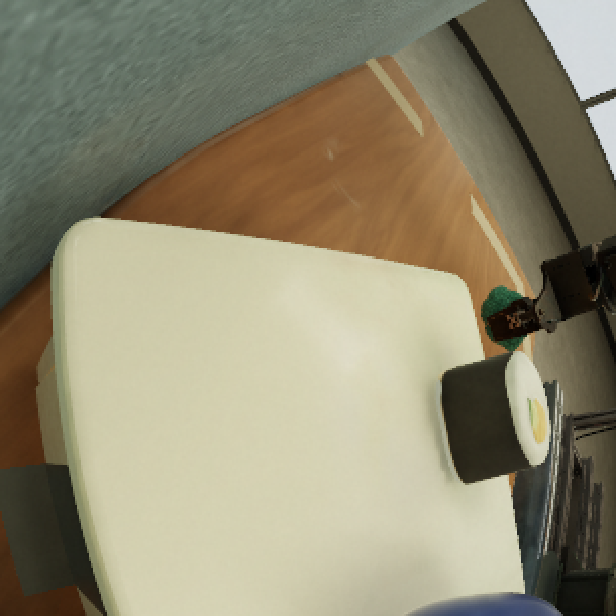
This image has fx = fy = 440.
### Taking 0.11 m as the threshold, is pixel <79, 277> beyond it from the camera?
No.

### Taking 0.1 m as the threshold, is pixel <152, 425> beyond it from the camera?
No.

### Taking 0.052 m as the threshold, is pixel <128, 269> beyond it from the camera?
Yes.

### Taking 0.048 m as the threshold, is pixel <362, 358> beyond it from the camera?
Yes.

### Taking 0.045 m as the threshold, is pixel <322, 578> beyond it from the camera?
Yes.

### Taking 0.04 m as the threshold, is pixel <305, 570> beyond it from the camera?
Yes.

